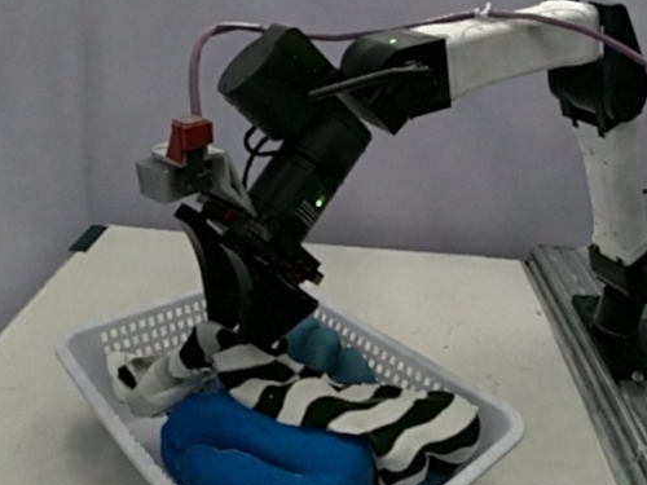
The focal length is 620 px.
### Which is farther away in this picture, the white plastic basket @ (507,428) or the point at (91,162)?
I think the point at (91,162).

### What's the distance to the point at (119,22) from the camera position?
Somewhere near 94.2 centimetres.

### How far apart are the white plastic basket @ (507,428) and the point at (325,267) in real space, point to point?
About 50.3 centimetres, straight-line.

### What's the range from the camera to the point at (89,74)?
The camera is 98.0 centimetres from the point at (89,74).

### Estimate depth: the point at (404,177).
Somewhere near 102.0 centimetres.

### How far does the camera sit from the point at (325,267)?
The camera is 93.3 centimetres from the point at (325,267).

